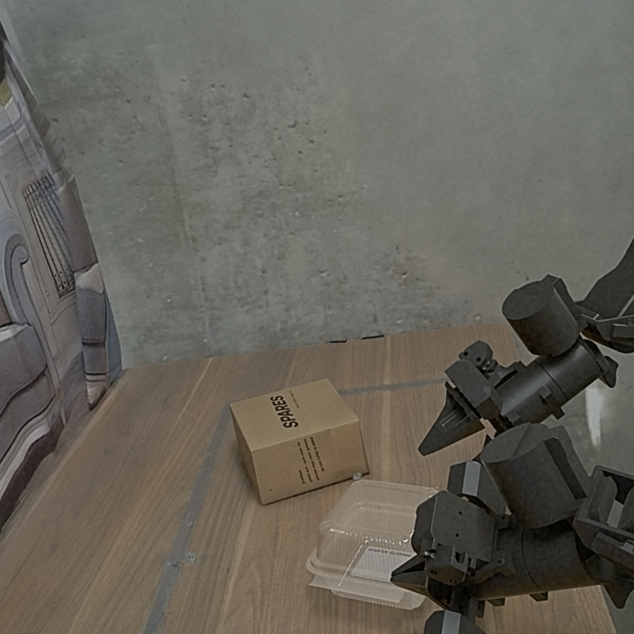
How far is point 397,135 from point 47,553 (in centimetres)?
87.1

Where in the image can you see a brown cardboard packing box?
(317,433)

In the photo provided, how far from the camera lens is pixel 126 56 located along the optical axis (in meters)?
1.422

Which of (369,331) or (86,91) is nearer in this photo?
(86,91)

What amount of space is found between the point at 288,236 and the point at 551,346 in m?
0.748

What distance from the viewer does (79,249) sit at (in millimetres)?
1400

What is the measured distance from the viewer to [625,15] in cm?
133.0

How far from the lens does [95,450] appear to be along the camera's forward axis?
1301 millimetres

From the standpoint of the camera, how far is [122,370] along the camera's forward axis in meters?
1.610

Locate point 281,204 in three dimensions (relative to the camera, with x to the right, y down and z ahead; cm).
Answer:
(-6.4, -20.2, 149.0)

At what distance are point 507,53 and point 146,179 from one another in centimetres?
65.9

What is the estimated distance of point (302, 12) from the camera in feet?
4.500

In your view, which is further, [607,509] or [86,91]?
[86,91]

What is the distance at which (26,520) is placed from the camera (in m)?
1.133

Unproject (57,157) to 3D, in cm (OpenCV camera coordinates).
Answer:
(-44.6, -27.4, 141.7)

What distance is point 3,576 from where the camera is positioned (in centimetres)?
101.5

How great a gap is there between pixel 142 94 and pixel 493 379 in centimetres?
86.7

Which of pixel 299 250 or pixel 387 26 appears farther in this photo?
pixel 299 250
